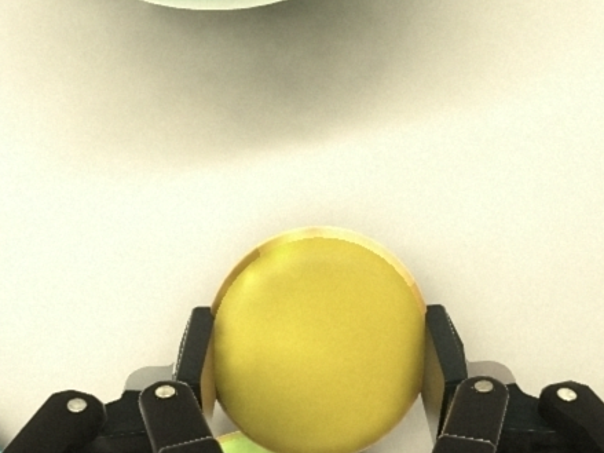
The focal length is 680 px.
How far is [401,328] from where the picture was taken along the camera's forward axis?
0.571 ft

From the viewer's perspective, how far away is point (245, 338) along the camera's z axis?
0.570ft

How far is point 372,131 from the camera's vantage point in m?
0.222

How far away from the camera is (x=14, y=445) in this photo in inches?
4.79

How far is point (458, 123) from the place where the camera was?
0.731ft

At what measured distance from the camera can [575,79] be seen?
0.734 feet

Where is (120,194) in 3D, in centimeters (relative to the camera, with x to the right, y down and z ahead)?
(-6.1, -1.0, 22.1)

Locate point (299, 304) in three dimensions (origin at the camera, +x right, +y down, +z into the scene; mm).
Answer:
(-1, 20, 174)

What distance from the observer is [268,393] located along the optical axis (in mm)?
174

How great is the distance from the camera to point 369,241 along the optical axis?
0.587ft

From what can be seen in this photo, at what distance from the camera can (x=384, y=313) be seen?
0.174 metres
